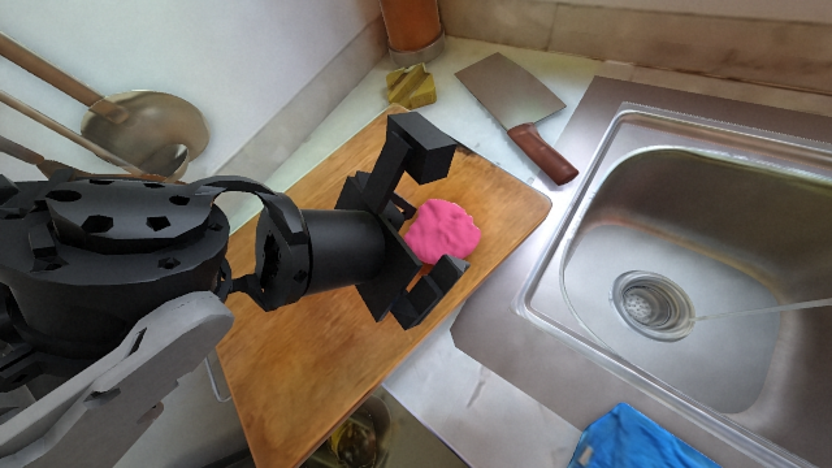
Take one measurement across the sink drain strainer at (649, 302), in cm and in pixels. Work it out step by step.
Actual span ≈ 6.1 cm
Edge pixels: (633, 319), (659, 293)
Span in pixels = sqrt((659 - 633)^2 + (319 - 293)^2) = 37 px
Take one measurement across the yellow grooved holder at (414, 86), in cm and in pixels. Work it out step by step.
Actual span ≈ 8.6 cm
Edge pixels: (387, 93), (433, 82)
Span in pixels = sqrt((433 - 387)^2 + (93 - 82)^2) = 47 px
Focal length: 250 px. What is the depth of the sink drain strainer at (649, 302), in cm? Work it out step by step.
Distance = focal length * actual span / span in pixels = 250 * 6.1 / 37 = 41.2 cm
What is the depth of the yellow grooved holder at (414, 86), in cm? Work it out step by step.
Distance = focal length * actual span / span in pixels = 250 * 8.6 / 47 = 45.7 cm
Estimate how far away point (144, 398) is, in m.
0.10
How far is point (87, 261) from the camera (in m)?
0.08
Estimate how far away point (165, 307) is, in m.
0.09
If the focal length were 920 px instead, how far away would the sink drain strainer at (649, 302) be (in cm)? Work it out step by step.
Distance = focal length * actual span / span in pixels = 920 * 6.1 / 37 = 151.7 cm
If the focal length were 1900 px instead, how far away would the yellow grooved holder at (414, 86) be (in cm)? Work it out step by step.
Distance = focal length * actual span / span in pixels = 1900 * 8.6 / 47 = 347.7 cm
